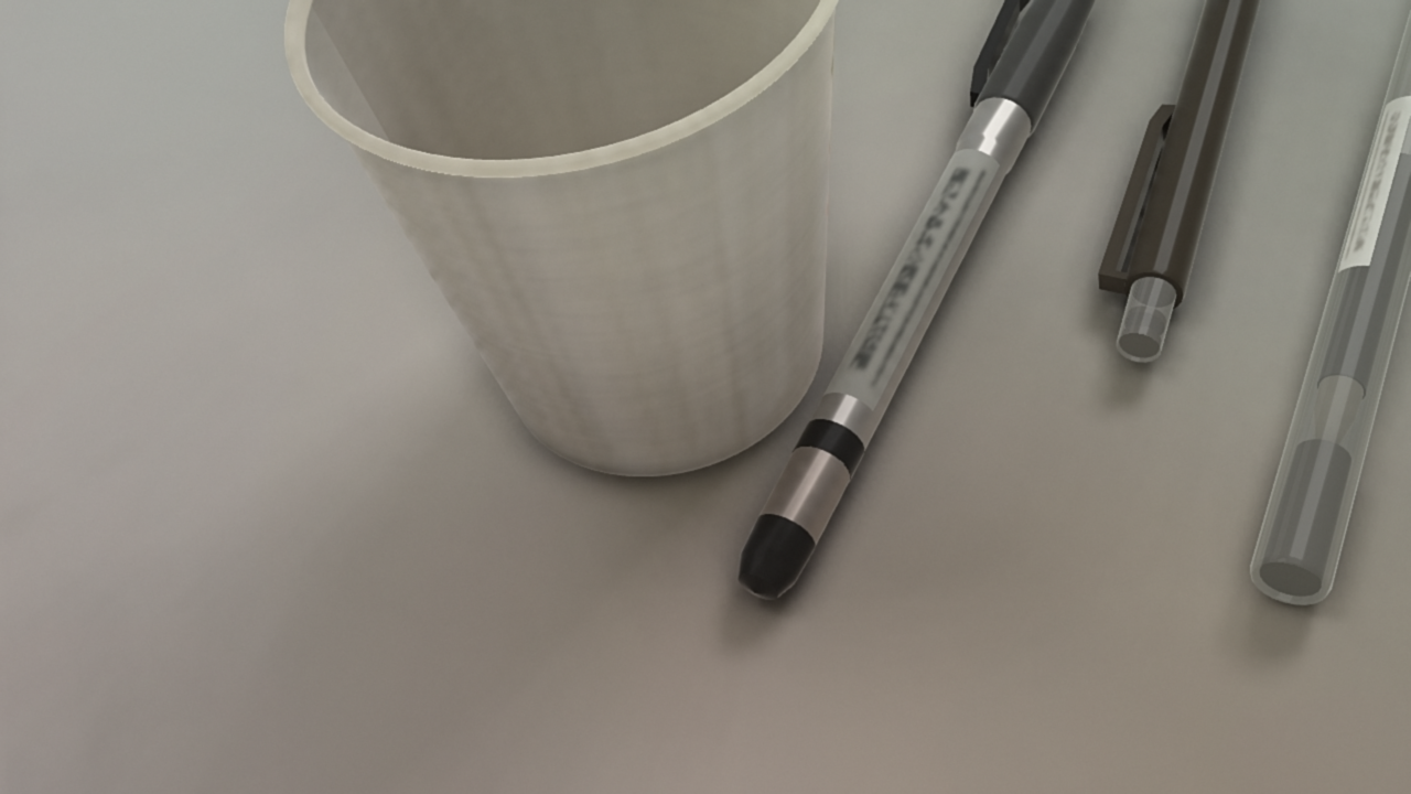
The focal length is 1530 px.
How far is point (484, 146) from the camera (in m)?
0.232
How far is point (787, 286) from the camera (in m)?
0.204
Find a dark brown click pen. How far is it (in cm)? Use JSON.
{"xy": [1228, 49], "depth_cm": 25.1}
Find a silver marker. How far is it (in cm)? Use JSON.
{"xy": [1006, 113], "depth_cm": 24.8}
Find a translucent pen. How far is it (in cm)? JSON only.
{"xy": [1306, 549], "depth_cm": 19.2}
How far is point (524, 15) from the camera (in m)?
0.225
